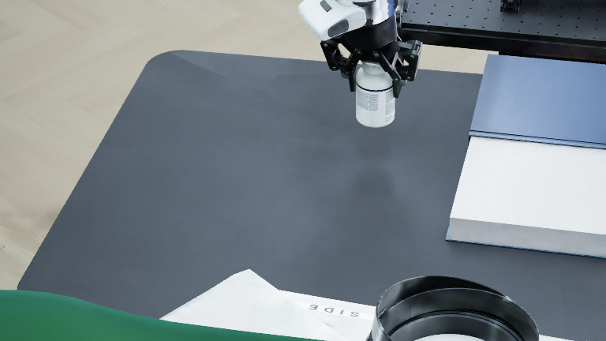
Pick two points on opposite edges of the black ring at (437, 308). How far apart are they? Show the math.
Real span ≈ 16.9 cm
Edges: (375, 308), (522, 308)
Span in pixels = 522 - 375 = 147 px
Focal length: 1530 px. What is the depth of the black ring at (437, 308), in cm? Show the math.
Distance = focal length * real span / span in pixels = 1530 * 16.9 / 147 = 175.9 cm
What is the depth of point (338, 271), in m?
2.056
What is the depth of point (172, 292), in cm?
203.2
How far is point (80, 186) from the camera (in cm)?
224.2
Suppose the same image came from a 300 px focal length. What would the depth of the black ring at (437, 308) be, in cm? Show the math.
Distance = focal length * real span / span in pixels = 300 * 16.9 / 147 = 34.5 cm
